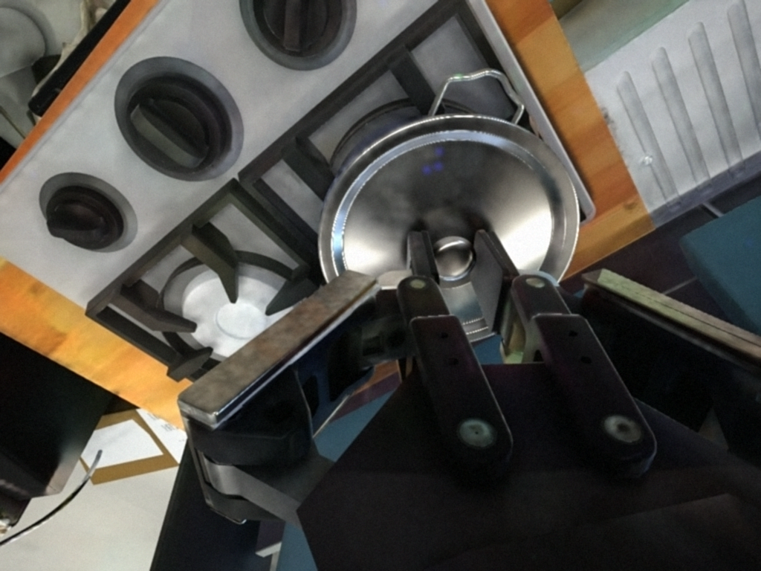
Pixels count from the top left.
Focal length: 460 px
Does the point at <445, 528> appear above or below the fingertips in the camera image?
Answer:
below
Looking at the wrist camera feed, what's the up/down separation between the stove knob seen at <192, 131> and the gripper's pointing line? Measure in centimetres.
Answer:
3.0 up
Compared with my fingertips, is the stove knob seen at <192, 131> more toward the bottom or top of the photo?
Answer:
top
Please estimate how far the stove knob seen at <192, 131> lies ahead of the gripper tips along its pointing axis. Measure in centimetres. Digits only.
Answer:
7.0
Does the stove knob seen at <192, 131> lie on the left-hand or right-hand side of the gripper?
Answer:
left
